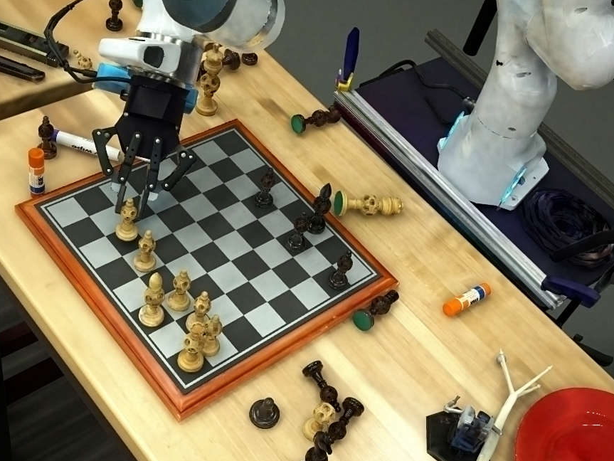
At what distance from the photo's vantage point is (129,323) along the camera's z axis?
100.6 cm

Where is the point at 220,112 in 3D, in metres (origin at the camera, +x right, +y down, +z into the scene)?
(-0.137, -0.189, 1.324)

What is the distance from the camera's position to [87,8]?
55.81 inches

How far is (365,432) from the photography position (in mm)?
1004

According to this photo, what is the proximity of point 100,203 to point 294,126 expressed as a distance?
35.7cm

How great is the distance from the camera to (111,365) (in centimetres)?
98.6

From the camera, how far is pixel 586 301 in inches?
51.86

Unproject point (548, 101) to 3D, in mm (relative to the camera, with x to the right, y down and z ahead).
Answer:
(380, -202, 1308)

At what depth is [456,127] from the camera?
145.1cm

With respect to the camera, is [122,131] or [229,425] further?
[122,131]

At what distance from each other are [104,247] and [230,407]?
0.27m

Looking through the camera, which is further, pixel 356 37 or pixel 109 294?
pixel 356 37

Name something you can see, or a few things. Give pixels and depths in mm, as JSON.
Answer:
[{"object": "light pawn", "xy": [128, 232], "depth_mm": 1064}]

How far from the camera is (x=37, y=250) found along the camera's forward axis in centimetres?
107.0

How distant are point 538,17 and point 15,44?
790 mm

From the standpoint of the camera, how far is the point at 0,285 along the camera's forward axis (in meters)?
1.16

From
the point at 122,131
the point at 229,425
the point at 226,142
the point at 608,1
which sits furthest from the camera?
the point at 226,142

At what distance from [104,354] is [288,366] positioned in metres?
0.23
